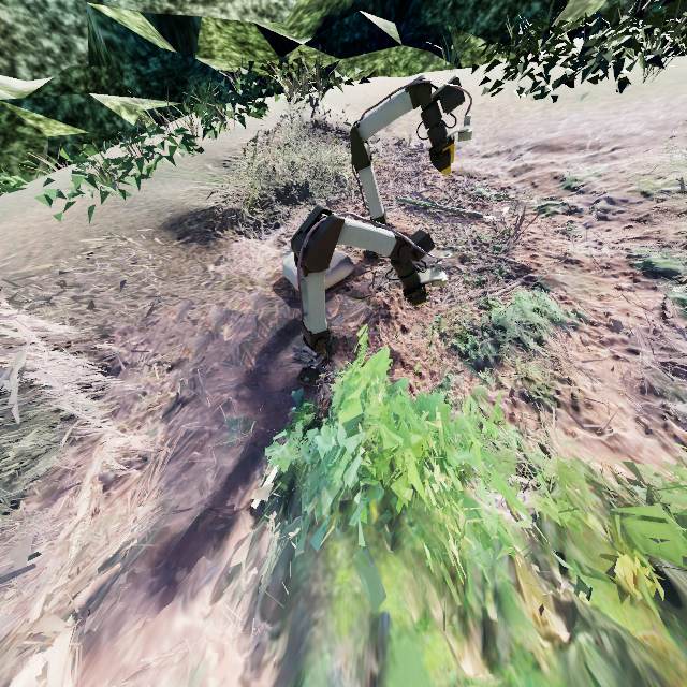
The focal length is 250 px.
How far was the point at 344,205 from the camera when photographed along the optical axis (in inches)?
64.69

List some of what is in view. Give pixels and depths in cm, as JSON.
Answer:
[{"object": "green leafy plant", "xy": [383, 461], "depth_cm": 49.1}]

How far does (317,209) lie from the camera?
22.14 inches

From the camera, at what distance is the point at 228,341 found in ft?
3.407

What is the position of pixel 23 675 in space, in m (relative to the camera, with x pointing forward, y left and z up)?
(0.476, 0.602, -0.624)

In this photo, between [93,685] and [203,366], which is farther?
[203,366]

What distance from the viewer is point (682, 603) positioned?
395 millimetres

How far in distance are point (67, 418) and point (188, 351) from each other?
1.406 ft

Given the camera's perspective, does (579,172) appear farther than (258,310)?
Yes

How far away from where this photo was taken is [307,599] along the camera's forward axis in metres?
0.479

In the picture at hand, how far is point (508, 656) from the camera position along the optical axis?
0.401 m

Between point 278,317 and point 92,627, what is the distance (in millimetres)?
909

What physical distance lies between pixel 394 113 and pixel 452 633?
1.306 metres

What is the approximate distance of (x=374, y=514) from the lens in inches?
21.15

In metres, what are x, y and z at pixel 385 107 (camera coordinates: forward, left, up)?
(0.817, -0.137, 0.760)

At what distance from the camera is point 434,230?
1.307 meters

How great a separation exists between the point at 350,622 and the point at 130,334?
4.029ft

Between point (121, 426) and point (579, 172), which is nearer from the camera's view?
point (121, 426)
